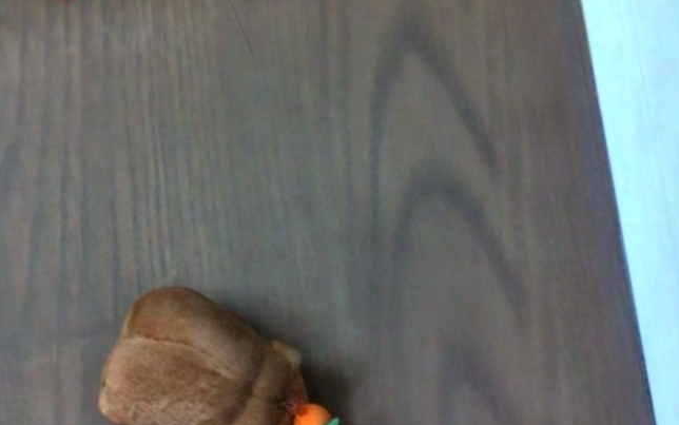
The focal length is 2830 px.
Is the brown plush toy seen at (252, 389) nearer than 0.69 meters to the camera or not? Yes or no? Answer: no
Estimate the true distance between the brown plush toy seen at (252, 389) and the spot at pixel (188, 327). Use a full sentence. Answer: The 3D distance between the brown plush toy seen at (252, 389) and the spot at pixel (188, 327) comes to 0.05 meters.
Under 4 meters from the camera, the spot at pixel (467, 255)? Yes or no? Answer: yes
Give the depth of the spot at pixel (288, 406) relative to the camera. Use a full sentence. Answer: Seen from the camera, the spot at pixel (288, 406) lies at a depth of 1.53 meters.
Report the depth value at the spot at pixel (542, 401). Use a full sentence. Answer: Looking through the camera, the spot at pixel (542, 401) is about 1.59 meters away.
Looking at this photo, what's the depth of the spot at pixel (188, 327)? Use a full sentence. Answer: Measured from the camera, the spot at pixel (188, 327) is 1.51 meters away.
